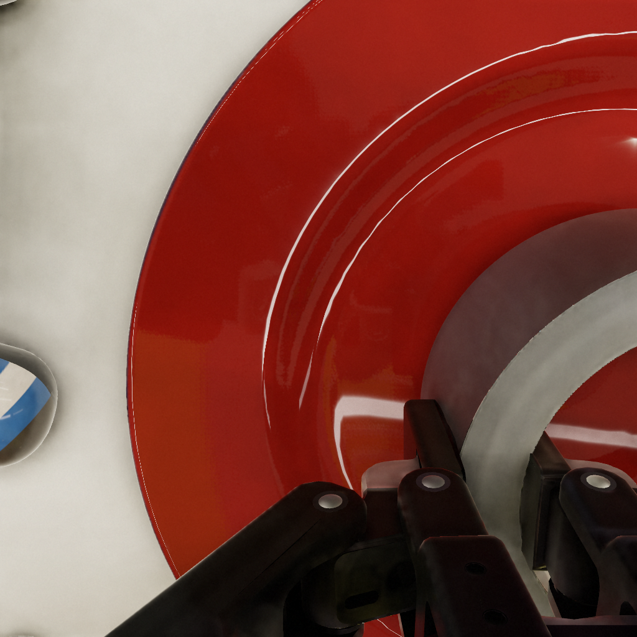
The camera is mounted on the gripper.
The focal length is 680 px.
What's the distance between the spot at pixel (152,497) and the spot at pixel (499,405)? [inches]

4.1

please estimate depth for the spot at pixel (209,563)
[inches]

3.8

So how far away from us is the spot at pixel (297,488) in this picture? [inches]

4.6

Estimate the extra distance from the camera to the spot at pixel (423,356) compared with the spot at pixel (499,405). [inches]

2.6

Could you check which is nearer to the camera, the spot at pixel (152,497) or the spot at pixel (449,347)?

spot at pixel (449,347)

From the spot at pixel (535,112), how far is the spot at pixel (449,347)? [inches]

2.7

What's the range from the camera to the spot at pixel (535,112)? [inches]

7.1

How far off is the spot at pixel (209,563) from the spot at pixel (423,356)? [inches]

4.5

